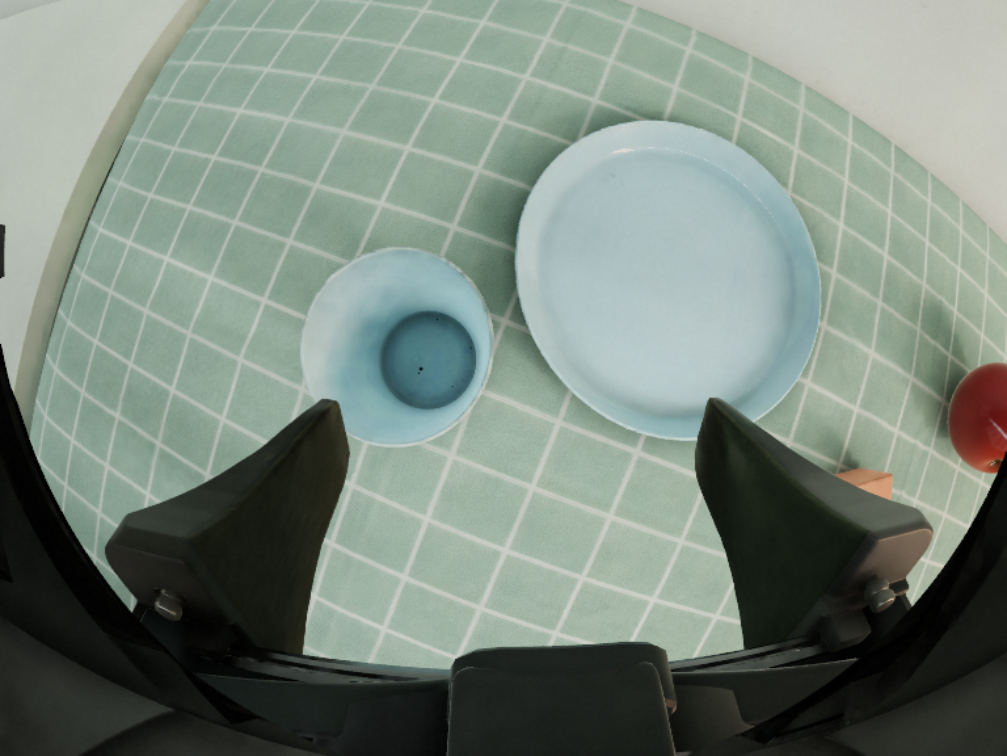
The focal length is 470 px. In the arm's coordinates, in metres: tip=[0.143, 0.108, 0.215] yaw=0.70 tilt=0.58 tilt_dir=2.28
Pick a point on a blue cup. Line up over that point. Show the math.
Blue cup: pixel (416, 379)
Going straight down, the gripper lands at: (515, 409)
Gap right in the picture ~ -0.053 m
Gap up in the picture ~ 0.016 m
Picture right, in the arm's axes = (cos(yaw), sin(yaw)) = (cos(0.70), sin(0.70)) = (0.765, 0.644)
Picture up, in the arm's axes = (-sin(yaw), cos(yaw)) = (-0.644, 0.765)
Move = gap right * picture right + gap up * picture up = -0.053 * (0.765, 0.644) + 0.016 * (-0.644, 0.765) = (-0.051, -0.022) m
New position = tip + move = (0.143, 0.108) + (-0.051, -0.022) = (0.092, 0.086) m
Distance to move = sqrt((-0.051)**2 + (-0.022)**2) = 0.056 m
Lined up before moving (within 0.02 m)? 0.056 >= 0.02, so no
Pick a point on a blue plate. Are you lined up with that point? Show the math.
Blue plate: pixel (721, 310)
Going straight down, the gripper lands at: (515, 409)
Gap right in the picture ~ 0.118 m
Gap up in the picture ~ 0.055 m
Picture right, in the arm's axes = (cos(yaw), sin(yaw)) = (cos(0.70), sin(0.70)) = (0.765, 0.644)
Picture up, in the arm's axes = (-sin(yaw), cos(yaw)) = (-0.644, 0.765)
Move = gap right * picture right + gap up * picture up = 0.118 * (0.765, 0.644) + 0.055 * (-0.644, 0.765) = (0.055, 0.118) m
New position = tip + move = (0.143, 0.108) + (0.055, 0.118) = (0.198, 0.226) m
Distance to move = sqrt(0.055**2 + 0.118**2) = 0.130 m
Lined up (within 0.02 m)? 0.130 >= 0.02, so no
